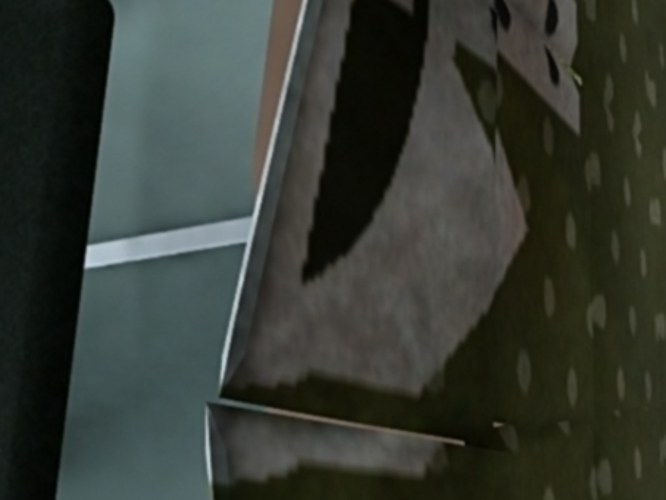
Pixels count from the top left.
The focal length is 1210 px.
Looking through the camera, the surface at column 419, row 171 is about 8 inches away.
In the depth comparison of the surface at column 382, row 446 and the surface at column 177, row 481, the closer one is the surface at column 382, row 446.
The range from the camera to the surface at column 185, row 252 is 61 inches.
The estimated depth of the surface at column 113, row 309 from the camera is 63 inches.
